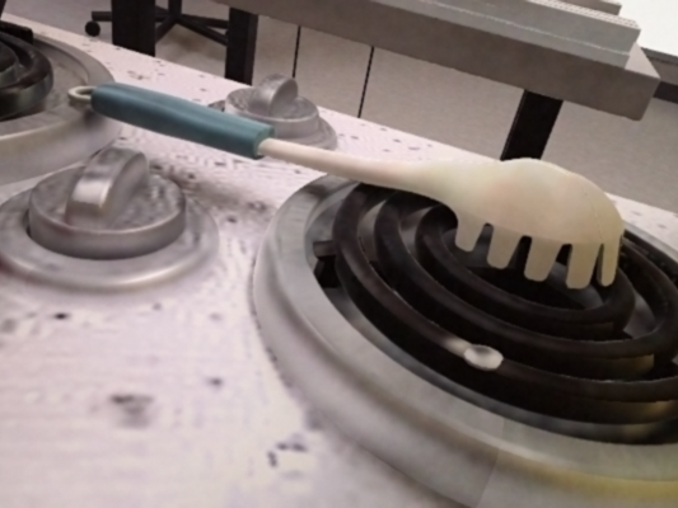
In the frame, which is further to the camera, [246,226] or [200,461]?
[246,226]

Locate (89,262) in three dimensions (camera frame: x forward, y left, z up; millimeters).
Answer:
(131, 56, -2)

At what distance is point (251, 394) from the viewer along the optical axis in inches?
4.47

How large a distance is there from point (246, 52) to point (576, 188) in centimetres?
85.8

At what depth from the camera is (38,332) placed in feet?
0.386

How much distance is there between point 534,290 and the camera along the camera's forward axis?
0.144 meters

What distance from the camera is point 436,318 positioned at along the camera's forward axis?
0.120 m

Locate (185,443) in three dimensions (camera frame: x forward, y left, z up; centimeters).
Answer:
(10.2, 2.7, -3.3)

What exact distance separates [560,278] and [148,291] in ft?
0.358

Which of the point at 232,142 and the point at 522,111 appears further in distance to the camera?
the point at 522,111

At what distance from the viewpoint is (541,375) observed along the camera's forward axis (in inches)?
4.13

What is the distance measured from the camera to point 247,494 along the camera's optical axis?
0.313 feet

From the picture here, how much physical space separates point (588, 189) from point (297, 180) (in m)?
0.098

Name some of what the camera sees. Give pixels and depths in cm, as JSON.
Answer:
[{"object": "white pasta spoon", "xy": [548, 219], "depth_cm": 12.8}, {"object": "stove knob", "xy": [99, 210], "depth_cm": 12.9}]

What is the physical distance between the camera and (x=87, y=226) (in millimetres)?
130

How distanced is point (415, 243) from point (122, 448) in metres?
0.082

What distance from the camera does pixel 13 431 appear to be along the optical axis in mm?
98

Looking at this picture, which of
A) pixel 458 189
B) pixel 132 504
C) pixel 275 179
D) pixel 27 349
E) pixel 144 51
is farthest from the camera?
pixel 144 51
